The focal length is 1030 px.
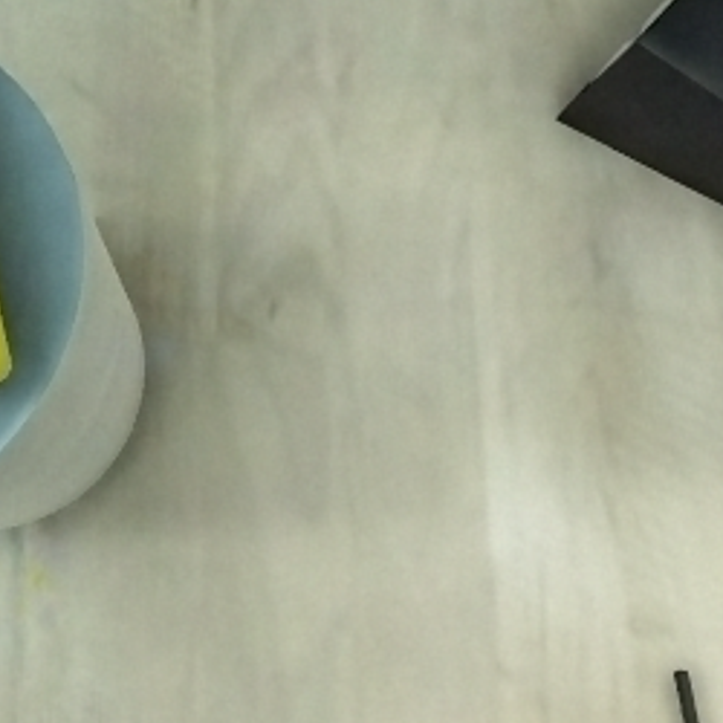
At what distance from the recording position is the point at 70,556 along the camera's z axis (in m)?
0.323

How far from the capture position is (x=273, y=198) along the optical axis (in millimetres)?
348

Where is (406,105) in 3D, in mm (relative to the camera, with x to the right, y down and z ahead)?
(16, -91, 359)

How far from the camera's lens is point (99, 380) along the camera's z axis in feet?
0.755

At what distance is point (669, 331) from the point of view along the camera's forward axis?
1.181 feet

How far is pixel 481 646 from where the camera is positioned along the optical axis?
33.7cm

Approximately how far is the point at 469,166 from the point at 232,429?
0.402 ft

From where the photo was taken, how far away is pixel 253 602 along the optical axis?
1.079 feet

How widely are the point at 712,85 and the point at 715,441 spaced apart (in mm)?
115

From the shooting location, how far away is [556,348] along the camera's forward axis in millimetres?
354

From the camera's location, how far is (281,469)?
336 mm

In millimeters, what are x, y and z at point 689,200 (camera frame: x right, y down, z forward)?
(113, -57, 368)

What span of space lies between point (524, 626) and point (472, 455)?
0.054 meters

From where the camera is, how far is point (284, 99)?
354 millimetres

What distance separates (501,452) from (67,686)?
0.507ft

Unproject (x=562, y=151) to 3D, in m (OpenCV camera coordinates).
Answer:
(0.070, -0.074, 0.364)
